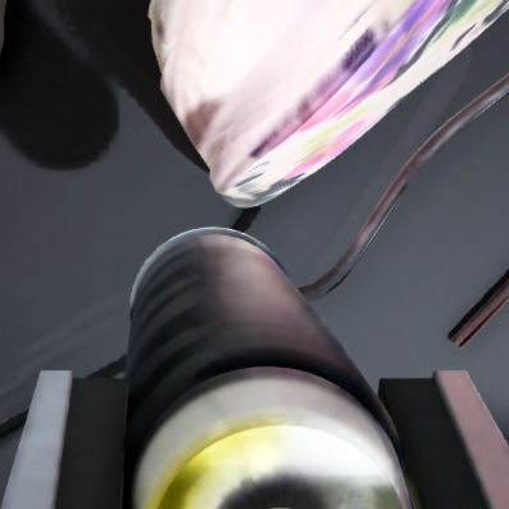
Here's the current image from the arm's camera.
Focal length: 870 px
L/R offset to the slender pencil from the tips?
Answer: Right by 9.3 centimetres
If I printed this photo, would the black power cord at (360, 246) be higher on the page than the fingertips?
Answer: Yes
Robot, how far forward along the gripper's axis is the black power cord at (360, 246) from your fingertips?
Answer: 12.8 centimetres
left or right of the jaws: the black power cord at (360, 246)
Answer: Right
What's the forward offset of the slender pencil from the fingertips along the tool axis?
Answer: 15.2 centimetres
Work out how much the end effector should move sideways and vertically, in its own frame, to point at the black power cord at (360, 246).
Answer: Right by 4.6 centimetres and down by 4.6 centimetres
